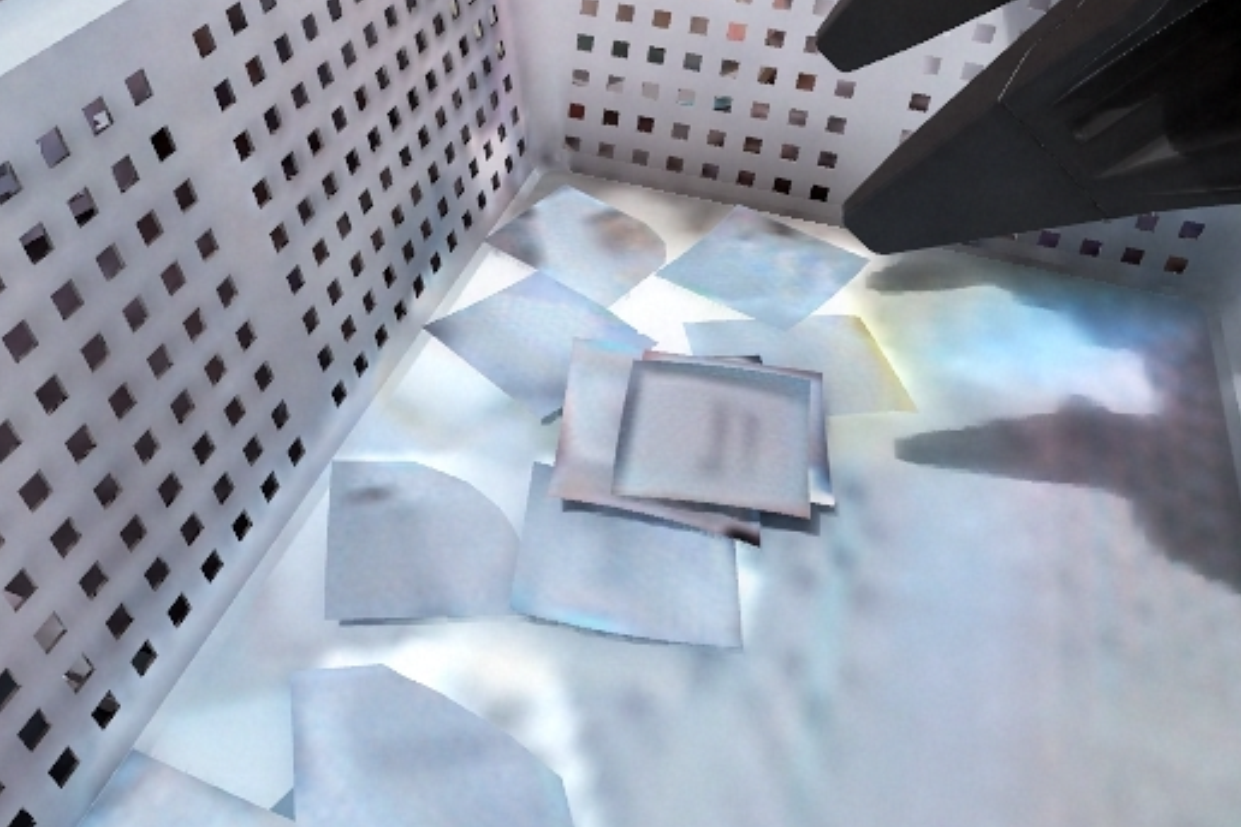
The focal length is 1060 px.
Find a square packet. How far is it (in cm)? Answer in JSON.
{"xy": [717, 450], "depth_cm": 25.8}
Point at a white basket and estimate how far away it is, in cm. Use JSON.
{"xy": [1081, 429], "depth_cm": 28.4}
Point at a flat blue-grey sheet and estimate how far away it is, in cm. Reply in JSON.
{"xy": [410, 542], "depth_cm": 24.6}
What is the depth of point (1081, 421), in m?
0.286
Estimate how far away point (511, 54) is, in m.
0.356
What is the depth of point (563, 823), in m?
0.199
